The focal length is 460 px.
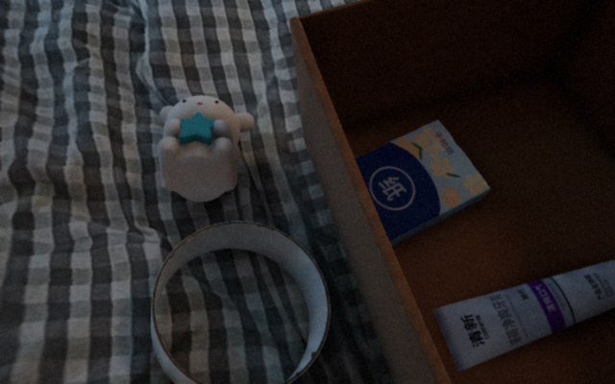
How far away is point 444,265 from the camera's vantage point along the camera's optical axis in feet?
0.884

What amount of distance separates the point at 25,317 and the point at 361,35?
0.211 m

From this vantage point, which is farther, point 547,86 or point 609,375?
point 547,86

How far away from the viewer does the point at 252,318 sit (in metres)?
0.256

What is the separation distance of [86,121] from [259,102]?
0.113 meters

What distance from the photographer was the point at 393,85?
11.09 inches

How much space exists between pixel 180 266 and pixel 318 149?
0.098 m

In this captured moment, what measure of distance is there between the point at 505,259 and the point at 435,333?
0.204 feet

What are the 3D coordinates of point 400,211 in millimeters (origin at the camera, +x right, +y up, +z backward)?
(53, -11, -264)

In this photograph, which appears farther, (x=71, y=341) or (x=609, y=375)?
(x=609, y=375)

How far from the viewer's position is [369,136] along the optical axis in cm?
30.5

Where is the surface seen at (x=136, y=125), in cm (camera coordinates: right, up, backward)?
(-11.4, 4.5, -30.8)

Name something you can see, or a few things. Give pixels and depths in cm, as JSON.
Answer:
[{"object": "small white tube", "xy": [507, 320], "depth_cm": 24.9}, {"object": "white animal figurine", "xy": [184, 149], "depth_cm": 24.3}]

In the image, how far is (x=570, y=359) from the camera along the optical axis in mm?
247

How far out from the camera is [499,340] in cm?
24.7

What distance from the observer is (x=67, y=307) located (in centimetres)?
22.4

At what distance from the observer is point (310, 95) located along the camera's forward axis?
213 millimetres

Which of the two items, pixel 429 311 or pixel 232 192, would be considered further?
pixel 232 192
